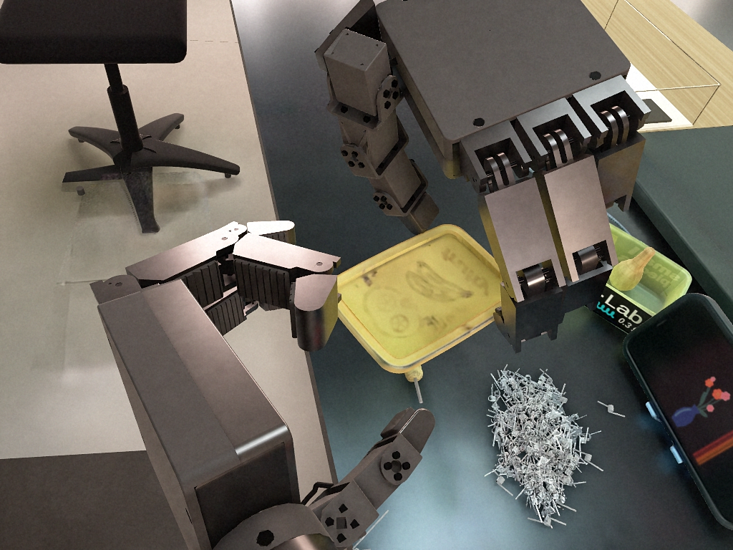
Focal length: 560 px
Which is farther out, the yellow tray at (412, 281) or pixel (331, 287)?
[A] the yellow tray at (412, 281) [B] pixel (331, 287)

[A]

I need the actual distance from pixel (331, 287) to the yellow tray at (412, 281), not the on-screen one.
[A] 5.5cm [B] 19.1cm [C] 12.6cm [D] 8.4cm

[C]

Answer this for the image: pixel (473, 157) closer to the camera than pixel (264, 133)?
[A] No [B] Yes

[B]

In this picture, how far from the camera is pixel (363, 278)?
[A] 279.0cm [B] 35.5cm [C] 140.3cm [D] 70.6cm

[B]

Which is farther out, pixel (421, 113) or pixel (346, 544)?
[A] pixel (421, 113) [B] pixel (346, 544)

[A]

